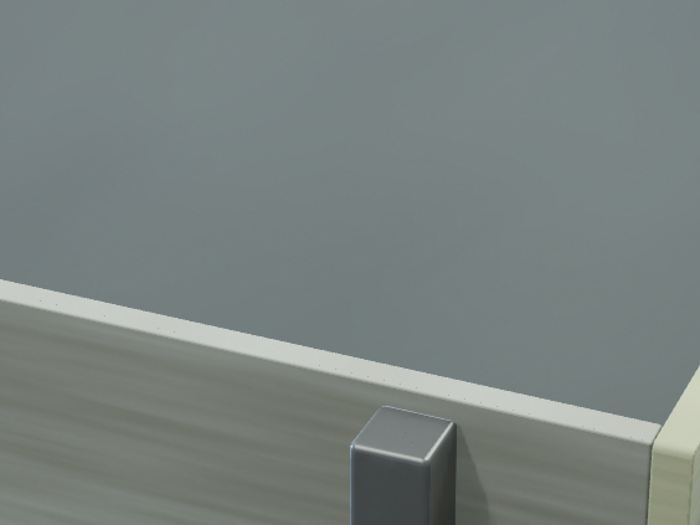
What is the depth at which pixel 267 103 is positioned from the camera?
0.845m

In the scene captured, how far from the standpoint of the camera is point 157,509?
63.5 cm

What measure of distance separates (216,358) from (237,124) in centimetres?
25.8

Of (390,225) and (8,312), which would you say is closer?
(8,312)

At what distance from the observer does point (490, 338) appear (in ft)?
2.794

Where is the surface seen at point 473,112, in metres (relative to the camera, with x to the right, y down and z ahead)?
(0.040, -0.049, 0.814)

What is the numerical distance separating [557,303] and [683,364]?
46mm

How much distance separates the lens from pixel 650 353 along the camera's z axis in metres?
0.829

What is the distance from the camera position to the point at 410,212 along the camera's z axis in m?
0.842

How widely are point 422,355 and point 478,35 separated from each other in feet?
0.408

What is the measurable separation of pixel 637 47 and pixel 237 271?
178 mm

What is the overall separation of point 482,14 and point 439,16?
0.015 metres

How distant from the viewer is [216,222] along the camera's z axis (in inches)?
34.49

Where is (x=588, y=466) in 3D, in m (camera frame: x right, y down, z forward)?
(0.055, 0.047, 0.575)

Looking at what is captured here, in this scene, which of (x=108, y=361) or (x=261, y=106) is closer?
(x=108, y=361)

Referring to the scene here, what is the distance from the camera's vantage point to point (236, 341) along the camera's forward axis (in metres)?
0.605

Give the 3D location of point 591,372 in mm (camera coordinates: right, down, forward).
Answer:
(81, 37, 842)

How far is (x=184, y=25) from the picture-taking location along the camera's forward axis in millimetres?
844

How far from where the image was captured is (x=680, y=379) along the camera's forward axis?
0.829 m

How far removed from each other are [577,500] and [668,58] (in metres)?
0.234

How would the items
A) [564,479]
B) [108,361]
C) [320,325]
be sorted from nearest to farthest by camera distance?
[564,479], [108,361], [320,325]

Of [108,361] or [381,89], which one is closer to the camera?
[108,361]

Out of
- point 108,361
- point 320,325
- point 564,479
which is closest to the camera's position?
point 564,479
